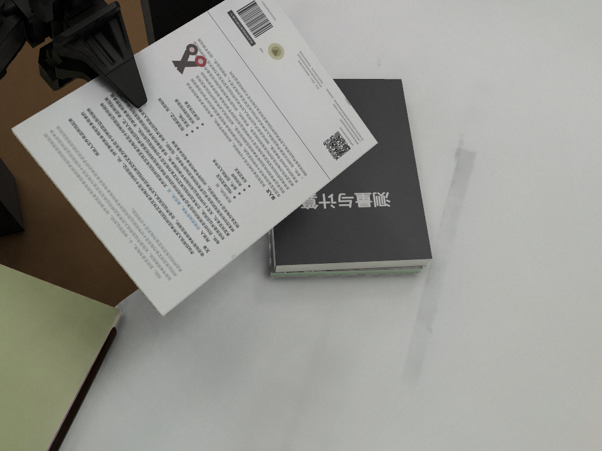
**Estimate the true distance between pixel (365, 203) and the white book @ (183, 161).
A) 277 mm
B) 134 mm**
A

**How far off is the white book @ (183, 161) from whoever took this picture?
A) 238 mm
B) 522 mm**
B

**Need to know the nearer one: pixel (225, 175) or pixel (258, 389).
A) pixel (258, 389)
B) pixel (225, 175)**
B

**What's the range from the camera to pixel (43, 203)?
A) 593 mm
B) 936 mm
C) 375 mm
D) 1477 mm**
D

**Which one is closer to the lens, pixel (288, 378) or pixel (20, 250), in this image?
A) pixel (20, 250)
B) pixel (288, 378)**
B

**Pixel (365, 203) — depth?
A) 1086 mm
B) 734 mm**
B

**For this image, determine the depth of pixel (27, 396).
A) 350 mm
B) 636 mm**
B

